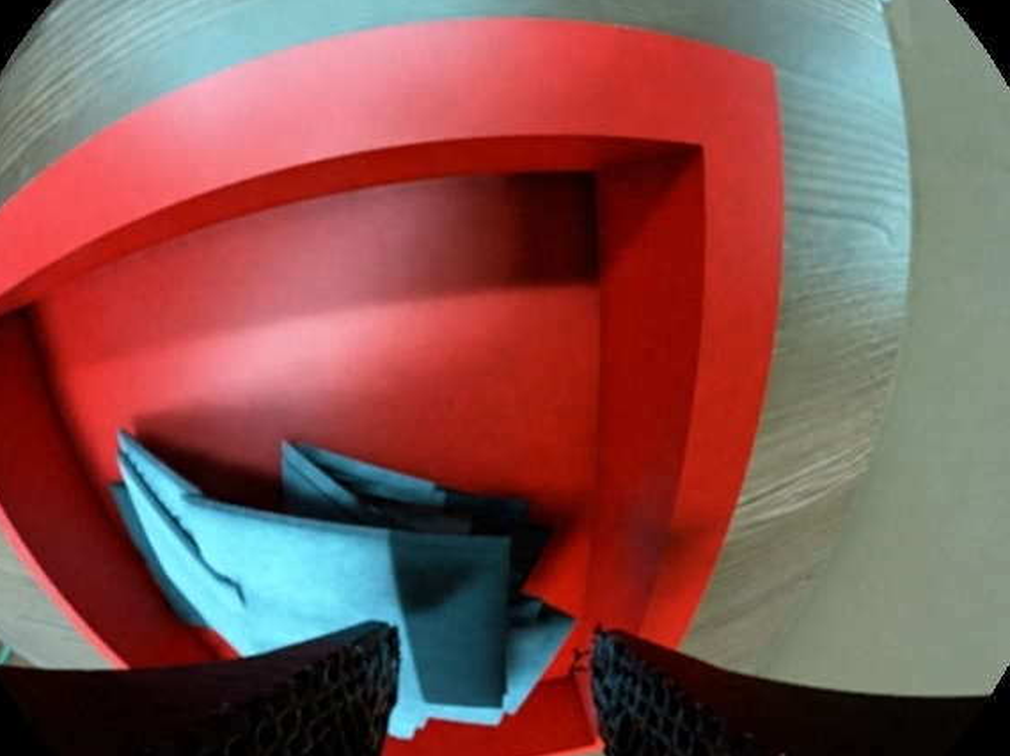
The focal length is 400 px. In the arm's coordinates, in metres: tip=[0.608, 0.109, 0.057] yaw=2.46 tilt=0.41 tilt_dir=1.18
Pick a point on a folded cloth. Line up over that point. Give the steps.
Folded cloth: pixel (386, 572)
Going straight down, the gripper lands at: (484, 608)
Error right in the picture ~ -0.021 m
Error up in the picture ~ 0.010 m
Picture right, in the arm's axes = (cos(yaw), sin(yaw)) = (cos(2.46), sin(2.46)) = (-0.777, 0.630)
Picture up, in the arm's axes = (-sin(yaw), cos(yaw)) = (-0.630, -0.777)
Move = error right * picture right + error up * picture up = -0.021 * (-0.777, 0.630) + 0.010 * (-0.630, -0.777) = (0.010, -0.021) m
Goal = tip + move = (0.608, 0.109) + (0.010, -0.021) = (0.618, 0.088) m
Length of the move = sqrt(0.010**2 + (-0.021)**2) = 0.023 m
Lined up to begin with (within 0.02 m)? 0.023 >= 0.02, so no
